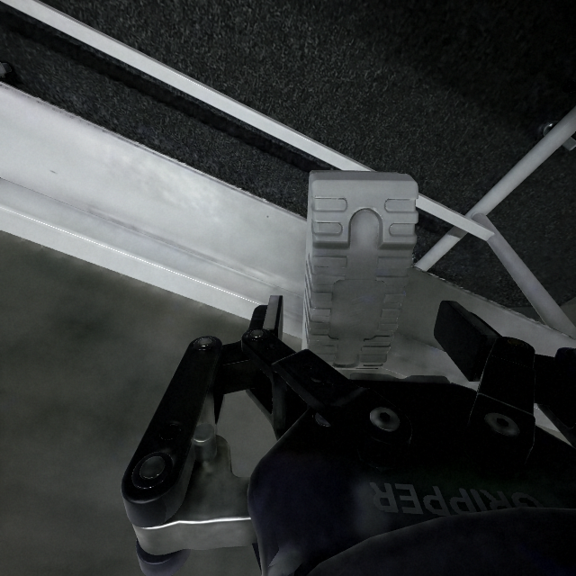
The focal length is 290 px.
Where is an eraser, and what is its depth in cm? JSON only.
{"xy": [362, 265], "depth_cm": 15.5}
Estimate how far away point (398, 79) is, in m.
0.679
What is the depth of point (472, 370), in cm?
12.1
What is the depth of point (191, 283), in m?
0.226
